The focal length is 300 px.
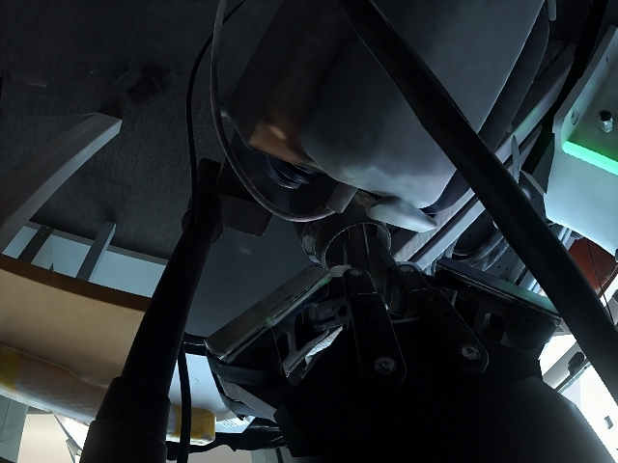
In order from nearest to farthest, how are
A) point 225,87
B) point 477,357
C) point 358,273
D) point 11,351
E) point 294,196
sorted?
point 477,357 < point 358,273 < point 294,196 < point 11,351 < point 225,87

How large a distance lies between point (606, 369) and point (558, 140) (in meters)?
0.251

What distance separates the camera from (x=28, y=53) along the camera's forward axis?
55.5 cm

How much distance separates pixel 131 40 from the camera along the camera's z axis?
679mm

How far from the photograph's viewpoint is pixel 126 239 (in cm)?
103.7

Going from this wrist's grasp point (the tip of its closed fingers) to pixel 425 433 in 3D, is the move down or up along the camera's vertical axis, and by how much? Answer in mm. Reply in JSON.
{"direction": "down", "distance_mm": 19}

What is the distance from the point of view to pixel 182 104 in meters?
0.841

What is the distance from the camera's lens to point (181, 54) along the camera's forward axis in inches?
29.65

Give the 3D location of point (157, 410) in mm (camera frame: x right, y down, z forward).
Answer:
(-48, 57, 75)

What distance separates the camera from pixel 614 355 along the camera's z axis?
0.057 ft

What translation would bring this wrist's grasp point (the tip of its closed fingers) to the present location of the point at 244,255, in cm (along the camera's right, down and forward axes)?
(-8.5, 0.7, 7.6)

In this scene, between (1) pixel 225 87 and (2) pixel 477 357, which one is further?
(1) pixel 225 87

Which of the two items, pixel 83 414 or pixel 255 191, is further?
pixel 83 414

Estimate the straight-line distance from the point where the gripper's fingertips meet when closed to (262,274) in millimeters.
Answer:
120

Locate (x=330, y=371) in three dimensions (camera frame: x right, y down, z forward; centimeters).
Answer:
(0.6, 4.0, 7.9)

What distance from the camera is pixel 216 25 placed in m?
0.128

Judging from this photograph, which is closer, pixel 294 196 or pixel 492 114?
pixel 492 114

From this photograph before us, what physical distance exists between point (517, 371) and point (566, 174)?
212mm

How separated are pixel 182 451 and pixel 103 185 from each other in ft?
3.605

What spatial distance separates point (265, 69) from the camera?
0.123 metres

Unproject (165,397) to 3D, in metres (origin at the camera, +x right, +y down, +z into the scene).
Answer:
(-0.048, 0.056, 0.082)

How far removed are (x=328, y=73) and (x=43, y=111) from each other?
1.128m

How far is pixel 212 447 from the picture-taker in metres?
0.517

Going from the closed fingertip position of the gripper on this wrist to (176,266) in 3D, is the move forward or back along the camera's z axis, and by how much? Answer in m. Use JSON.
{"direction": "back", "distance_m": 0.040}

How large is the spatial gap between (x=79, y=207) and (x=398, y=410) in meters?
1.237

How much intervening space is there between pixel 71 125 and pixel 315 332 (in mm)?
1096

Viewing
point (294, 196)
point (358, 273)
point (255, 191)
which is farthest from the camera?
point (294, 196)
